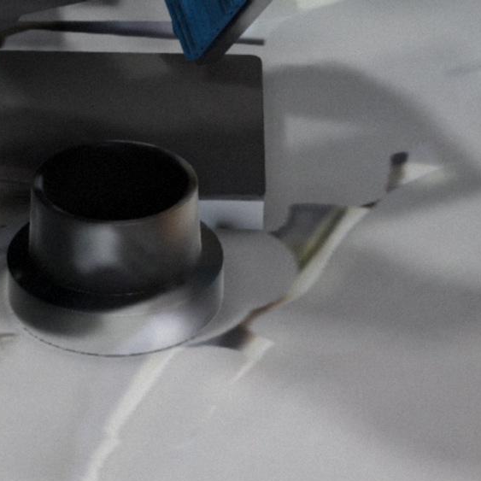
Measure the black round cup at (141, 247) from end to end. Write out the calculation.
True span ≈ 4.7 cm
Opposite edges: (8, 247), (222, 247)
Span in the image = 222 - 8 = 214 px
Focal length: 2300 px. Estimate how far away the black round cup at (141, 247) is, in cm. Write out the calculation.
Depth = focal length · true span / span in the image = 2300 · 4.7 / 214 = 50.5 cm
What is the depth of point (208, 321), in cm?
50.4
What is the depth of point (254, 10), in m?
0.55
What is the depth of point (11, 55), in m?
0.59
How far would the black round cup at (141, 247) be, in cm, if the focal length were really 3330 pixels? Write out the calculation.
Depth = focal length · true span / span in the image = 3330 · 4.7 / 214 = 73.1 cm
